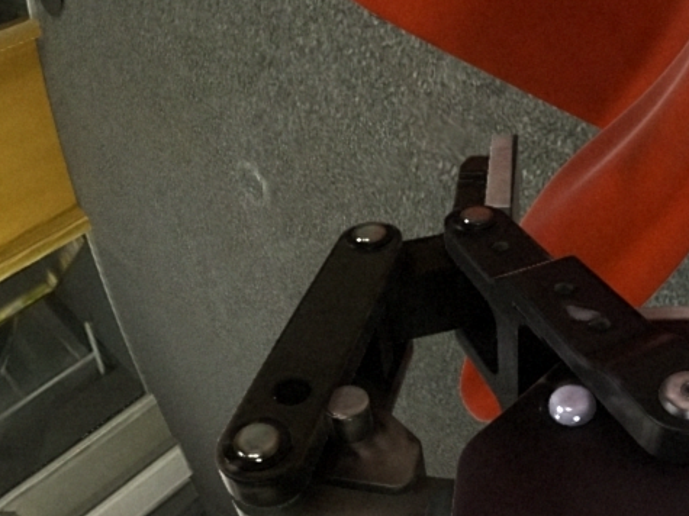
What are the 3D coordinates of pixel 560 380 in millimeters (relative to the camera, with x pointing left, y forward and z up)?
(-27, 82, -16)

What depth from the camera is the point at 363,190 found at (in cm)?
157.3

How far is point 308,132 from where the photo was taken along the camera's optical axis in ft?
5.293

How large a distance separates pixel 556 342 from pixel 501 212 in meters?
0.039

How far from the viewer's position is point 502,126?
1187 mm

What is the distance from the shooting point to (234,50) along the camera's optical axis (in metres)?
1.672

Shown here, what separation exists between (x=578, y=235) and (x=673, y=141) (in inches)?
2.77

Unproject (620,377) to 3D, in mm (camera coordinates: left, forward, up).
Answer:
(-30, 71, -14)

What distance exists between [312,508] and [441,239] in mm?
59

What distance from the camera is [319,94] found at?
1512 millimetres

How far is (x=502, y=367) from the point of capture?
0.107 metres

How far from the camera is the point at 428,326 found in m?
0.122

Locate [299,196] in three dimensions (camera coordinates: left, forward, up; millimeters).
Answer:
(119, 1778, 160)

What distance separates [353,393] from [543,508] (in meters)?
0.030

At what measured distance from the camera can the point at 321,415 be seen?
84 mm

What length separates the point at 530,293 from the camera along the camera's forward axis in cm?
9.0
